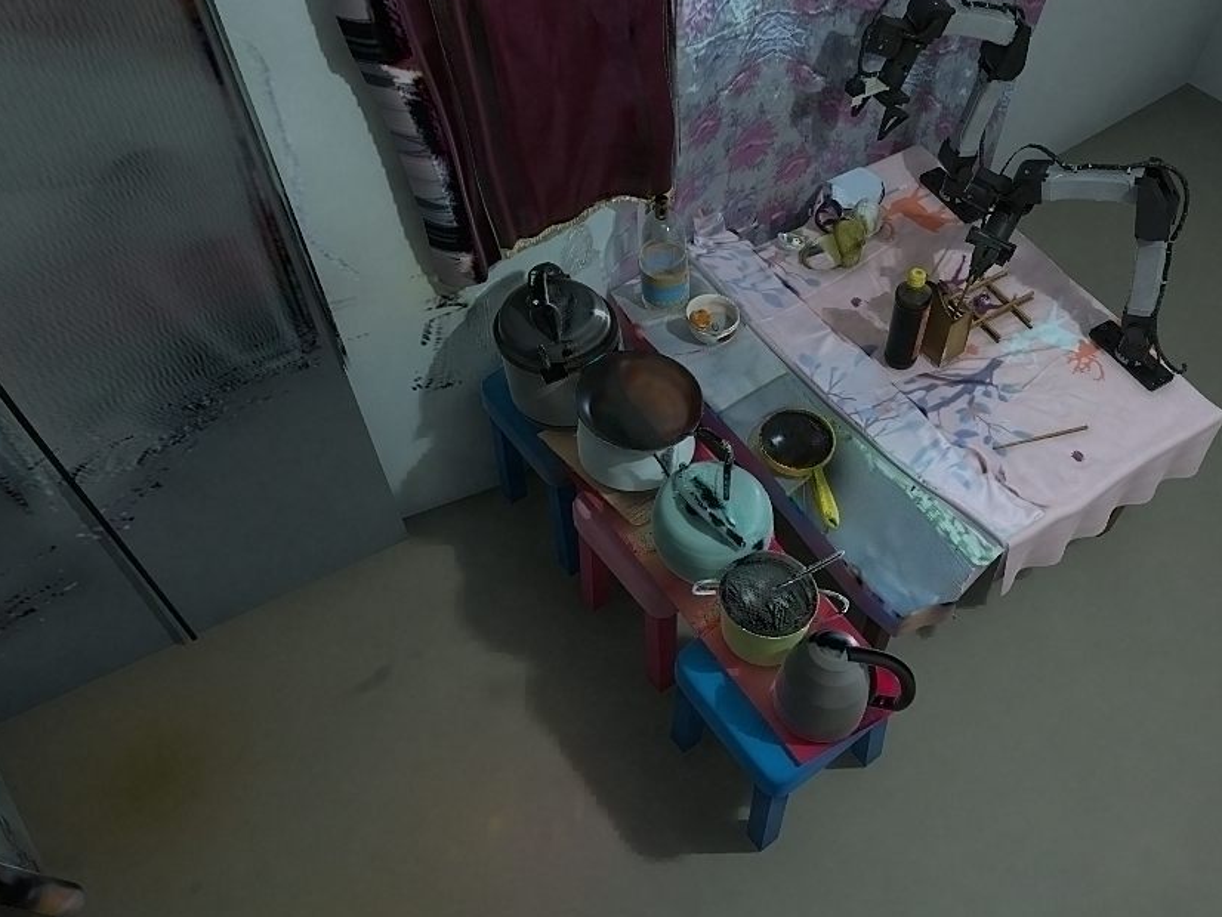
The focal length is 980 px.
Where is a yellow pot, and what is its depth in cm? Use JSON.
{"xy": [774, 595], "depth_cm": 172.4}
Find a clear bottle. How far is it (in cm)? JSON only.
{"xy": [672, 272], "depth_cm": 216.2}
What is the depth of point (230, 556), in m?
2.175
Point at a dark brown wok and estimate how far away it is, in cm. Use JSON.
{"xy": [642, 392], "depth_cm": 197.1}
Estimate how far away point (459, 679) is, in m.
2.262
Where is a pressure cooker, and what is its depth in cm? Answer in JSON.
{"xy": [570, 333], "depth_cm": 191.8}
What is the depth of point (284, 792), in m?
2.101
